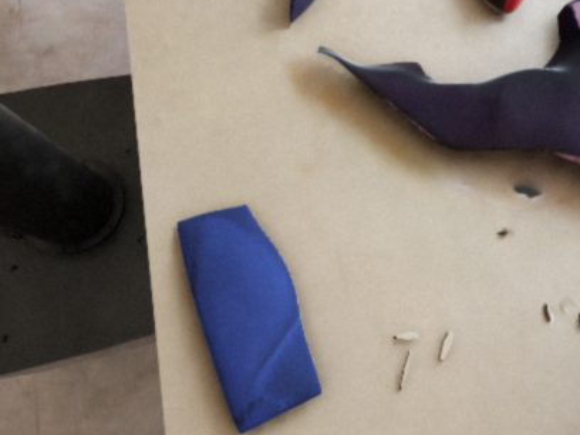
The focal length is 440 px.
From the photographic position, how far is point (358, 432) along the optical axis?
30.4 cm

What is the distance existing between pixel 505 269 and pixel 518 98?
13.8cm

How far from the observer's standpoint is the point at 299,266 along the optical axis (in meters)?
0.333

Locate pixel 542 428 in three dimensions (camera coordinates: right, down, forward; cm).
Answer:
(18.3, 15.2, 29.6)

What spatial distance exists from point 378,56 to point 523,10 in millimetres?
158

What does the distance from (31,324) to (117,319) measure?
14.8cm

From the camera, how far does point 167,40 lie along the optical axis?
382 millimetres

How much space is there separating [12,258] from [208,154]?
78.2cm

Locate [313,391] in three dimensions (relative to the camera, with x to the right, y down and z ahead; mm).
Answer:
(20, 116, 304)

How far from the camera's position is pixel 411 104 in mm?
336

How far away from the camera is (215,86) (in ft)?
1.216

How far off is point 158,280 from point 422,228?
19.7 cm

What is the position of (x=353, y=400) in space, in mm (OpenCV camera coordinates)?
(47, 126, 309)

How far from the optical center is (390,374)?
12.26 inches

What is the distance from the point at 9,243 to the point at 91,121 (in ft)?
0.944

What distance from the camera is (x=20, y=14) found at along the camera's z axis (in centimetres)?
158.6

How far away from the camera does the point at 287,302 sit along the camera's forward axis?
318mm

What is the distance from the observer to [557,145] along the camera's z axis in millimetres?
313
